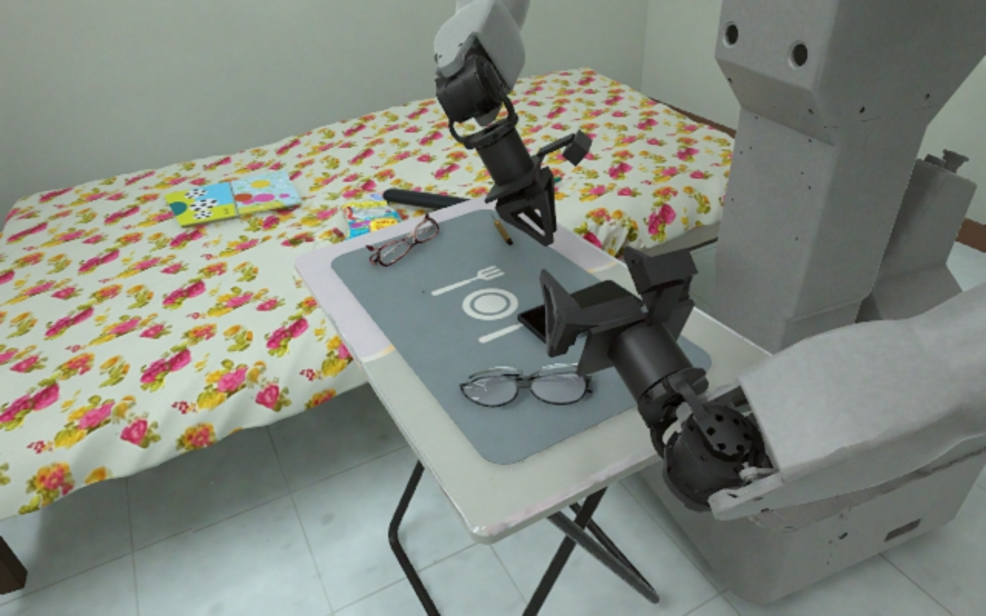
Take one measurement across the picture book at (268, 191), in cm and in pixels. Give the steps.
Physical size ≈ 14.7 cm
Endpoints: (235, 198), (293, 186)
Size in the image = √((293 − 235)² + (198 − 186)²) = 59 px
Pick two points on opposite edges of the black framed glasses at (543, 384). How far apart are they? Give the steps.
Physical size ≈ 14.1 cm
Endpoints: (460, 388), (589, 383)
Size in the image = √((589 − 460)² + (388 − 383)²) = 129 px
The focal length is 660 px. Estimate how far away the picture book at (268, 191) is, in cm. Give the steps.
Distance from the camera = focal length × physical size / size in the image = 660 × 14.7 / 59 = 164.4 cm
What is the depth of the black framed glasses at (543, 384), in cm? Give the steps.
Distance from the camera = focal length × physical size / size in the image = 660 × 14.1 / 129 = 72.1 cm
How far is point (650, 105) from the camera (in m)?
2.039
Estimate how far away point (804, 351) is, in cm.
47.7
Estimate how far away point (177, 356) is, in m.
1.154
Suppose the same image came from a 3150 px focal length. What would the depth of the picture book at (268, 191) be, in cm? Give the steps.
Distance from the camera = focal length × physical size / size in the image = 3150 × 14.7 / 59 = 784.8 cm
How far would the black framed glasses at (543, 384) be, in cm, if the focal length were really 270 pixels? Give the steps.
Distance from the camera = focal length × physical size / size in the image = 270 × 14.1 / 129 = 29.5 cm
